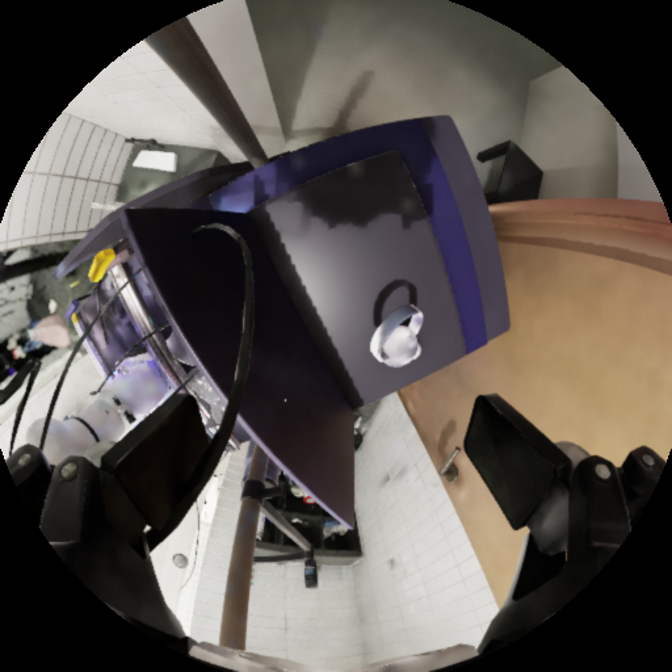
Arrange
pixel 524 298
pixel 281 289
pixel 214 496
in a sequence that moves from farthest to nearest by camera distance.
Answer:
pixel 214 496 → pixel 524 298 → pixel 281 289

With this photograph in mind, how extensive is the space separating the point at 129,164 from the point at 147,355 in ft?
3.269

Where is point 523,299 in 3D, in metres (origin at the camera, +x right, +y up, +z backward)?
(0.535, 0.103, -0.549)

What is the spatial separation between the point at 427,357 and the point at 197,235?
40.4 cm

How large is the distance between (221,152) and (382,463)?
1889mm

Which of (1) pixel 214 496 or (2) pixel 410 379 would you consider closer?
(2) pixel 410 379

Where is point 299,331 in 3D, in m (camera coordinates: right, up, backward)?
(-0.052, 0.007, -0.349)

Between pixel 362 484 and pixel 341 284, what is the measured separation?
1644mm

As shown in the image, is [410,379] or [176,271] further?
[410,379]

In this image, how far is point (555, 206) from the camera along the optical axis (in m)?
0.463

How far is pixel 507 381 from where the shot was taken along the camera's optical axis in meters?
0.565

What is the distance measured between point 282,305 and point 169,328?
35.9 centimetres

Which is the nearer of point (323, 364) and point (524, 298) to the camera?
point (323, 364)

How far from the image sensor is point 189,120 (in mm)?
426

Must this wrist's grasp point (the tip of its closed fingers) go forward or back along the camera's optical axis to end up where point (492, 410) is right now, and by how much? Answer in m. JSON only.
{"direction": "back", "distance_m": 0.025}

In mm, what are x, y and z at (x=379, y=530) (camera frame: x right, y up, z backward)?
(260, -1152, -1104)

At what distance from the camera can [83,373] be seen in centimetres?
80.6

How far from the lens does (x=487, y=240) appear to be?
474mm

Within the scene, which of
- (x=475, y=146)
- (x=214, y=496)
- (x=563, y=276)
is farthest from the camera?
(x=214, y=496)

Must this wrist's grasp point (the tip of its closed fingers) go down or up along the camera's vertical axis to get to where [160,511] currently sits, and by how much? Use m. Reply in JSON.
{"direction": "down", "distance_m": 0.019}

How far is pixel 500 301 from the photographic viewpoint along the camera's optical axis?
1.749ft

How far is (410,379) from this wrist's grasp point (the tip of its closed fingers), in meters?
0.394

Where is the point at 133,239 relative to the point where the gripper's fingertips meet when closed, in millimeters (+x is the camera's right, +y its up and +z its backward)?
(-132, 86, -32)

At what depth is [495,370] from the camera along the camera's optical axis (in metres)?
0.622

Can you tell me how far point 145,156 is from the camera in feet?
2.049

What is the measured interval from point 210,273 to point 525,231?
2.964 feet

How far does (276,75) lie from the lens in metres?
0.850
